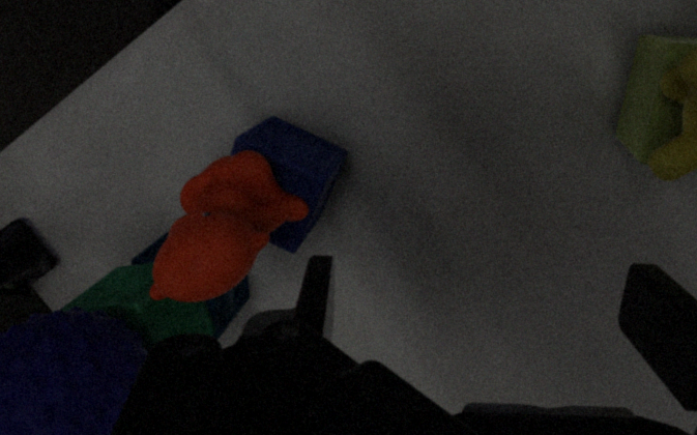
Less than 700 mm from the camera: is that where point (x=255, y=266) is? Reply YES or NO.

YES

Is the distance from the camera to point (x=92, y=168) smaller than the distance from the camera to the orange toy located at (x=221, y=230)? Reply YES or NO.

NO

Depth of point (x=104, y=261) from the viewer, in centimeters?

41.2 cm

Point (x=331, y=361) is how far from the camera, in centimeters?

10.0 cm

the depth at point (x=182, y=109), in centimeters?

34.7 cm

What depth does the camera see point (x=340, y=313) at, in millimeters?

381 mm

